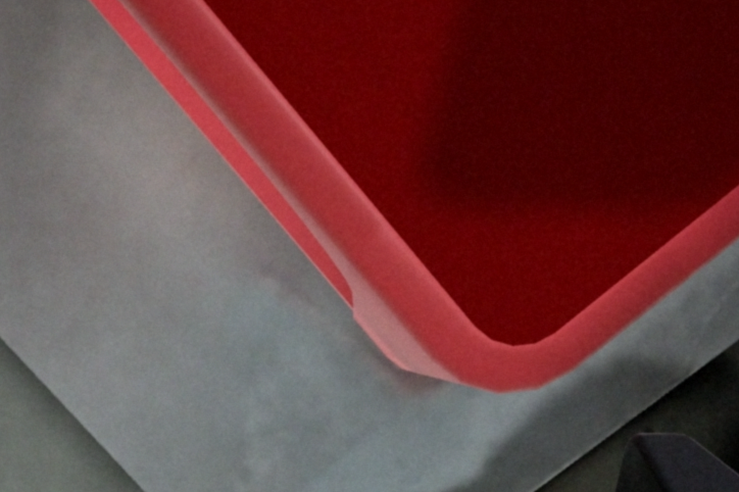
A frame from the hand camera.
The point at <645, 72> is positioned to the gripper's right.
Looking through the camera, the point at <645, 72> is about 8.0 inches away.
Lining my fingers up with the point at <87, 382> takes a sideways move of 3.9 inches to the left.
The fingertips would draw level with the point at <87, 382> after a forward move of 12.7 inches.
